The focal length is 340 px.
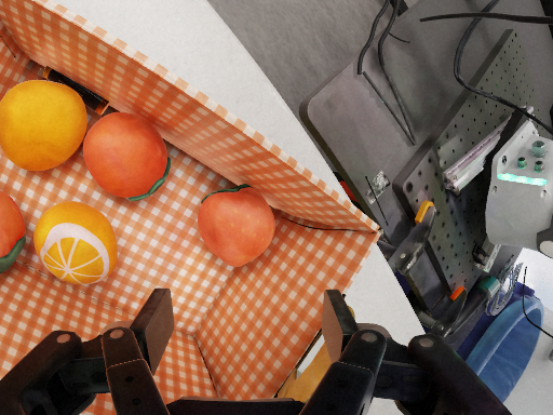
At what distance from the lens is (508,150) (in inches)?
16.44

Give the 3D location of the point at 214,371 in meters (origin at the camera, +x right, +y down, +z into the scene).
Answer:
(-0.046, 0.123, 0.230)

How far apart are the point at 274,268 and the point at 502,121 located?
0.511 meters

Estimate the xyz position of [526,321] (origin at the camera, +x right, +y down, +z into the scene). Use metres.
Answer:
(0.851, 0.365, 0.869)

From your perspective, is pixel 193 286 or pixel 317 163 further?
pixel 317 163

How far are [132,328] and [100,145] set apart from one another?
102 mm

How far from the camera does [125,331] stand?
0.317ft

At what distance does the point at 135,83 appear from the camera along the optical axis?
0.139 metres

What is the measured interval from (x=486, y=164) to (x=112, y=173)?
481 mm

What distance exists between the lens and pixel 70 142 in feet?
0.524

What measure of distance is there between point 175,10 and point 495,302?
76.8 centimetres

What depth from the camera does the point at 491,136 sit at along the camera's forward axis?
1.508 feet

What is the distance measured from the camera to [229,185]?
0.243 m

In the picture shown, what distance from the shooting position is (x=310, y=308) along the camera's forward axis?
0.204 m

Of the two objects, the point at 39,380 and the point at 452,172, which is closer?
the point at 39,380

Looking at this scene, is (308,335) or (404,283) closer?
(308,335)

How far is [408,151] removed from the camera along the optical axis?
1.370 ft

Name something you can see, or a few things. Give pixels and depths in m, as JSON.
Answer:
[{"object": "dark cord", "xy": [473, 14], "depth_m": 0.206}, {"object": "orange fruit toy", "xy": [61, 242], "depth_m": 0.161}, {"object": "plush orange", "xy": [54, 135], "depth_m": 0.147}, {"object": "red fruit toy", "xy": [229, 219], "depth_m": 0.196}]
